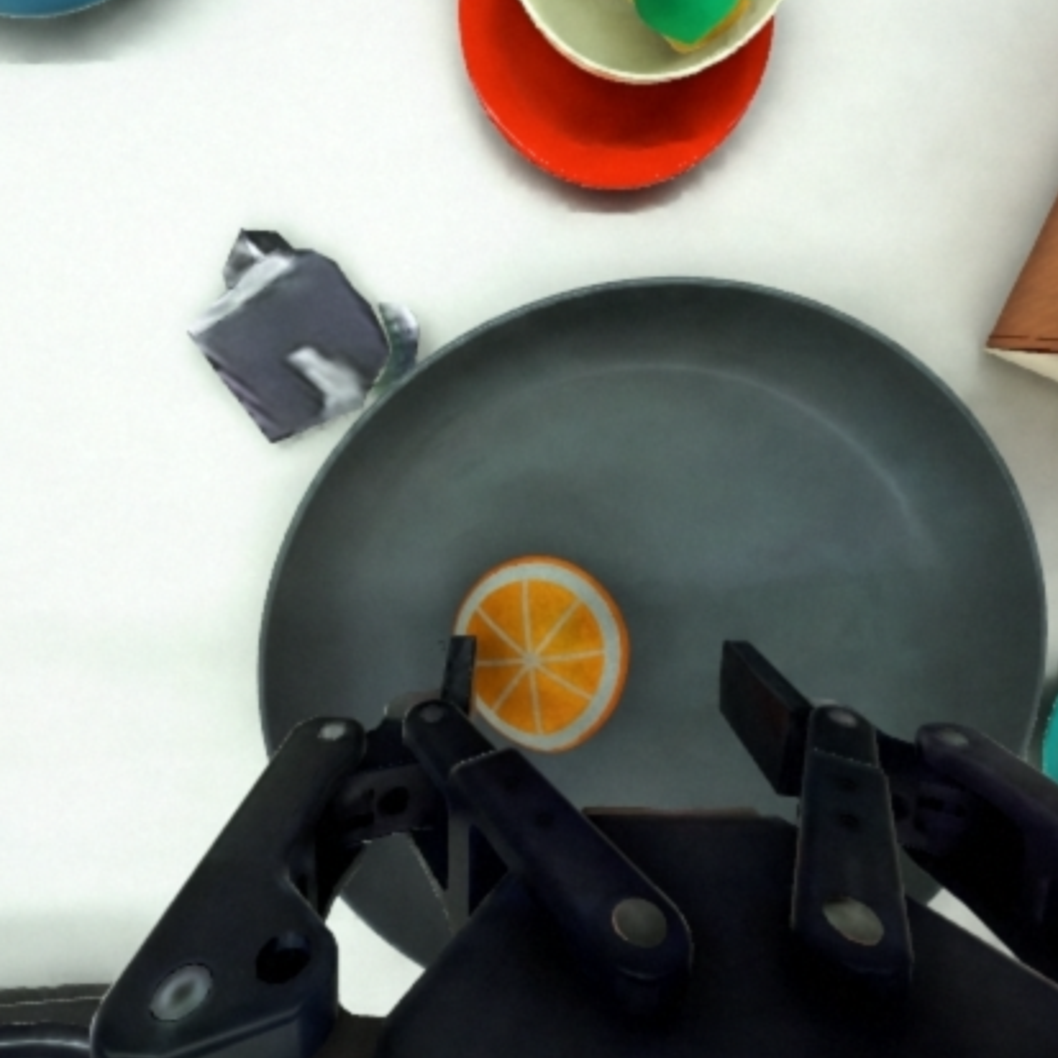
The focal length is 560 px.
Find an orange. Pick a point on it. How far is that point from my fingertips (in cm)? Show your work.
Where the fingertips would meet: at (594, 658), depth ≈ 16.7 cm
Orange: at (529, 623), depth ≈ 16.3 cm
Ahead = object depth - fingertip depth = 16.3 - 16.7 = -0.4 cm
Right of the fingertips ≈ -1.9 cm
Down from the fingertips ≈ -1.1 cm
Distance = √(ahead² + right² + down²) = √((-0.4)² + (-1.9)² + (-1.1)²) = 2.2 cm
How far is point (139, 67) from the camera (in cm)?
17.6
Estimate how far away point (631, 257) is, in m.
0.191
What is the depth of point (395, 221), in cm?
18.6
